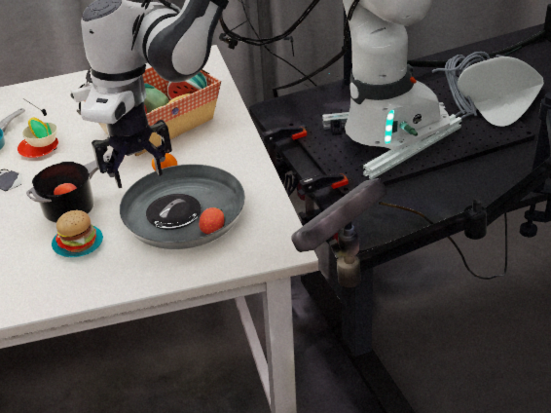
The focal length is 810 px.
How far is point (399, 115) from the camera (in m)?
1.691
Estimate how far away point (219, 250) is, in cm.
153.3
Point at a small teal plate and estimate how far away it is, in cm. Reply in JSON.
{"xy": [54, 242], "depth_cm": 159.7}
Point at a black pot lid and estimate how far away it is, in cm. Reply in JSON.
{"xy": [162, 216], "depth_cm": 160.2}
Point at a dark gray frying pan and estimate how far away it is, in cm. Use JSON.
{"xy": [220, 183], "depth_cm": 167.7}
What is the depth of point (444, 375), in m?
2.198
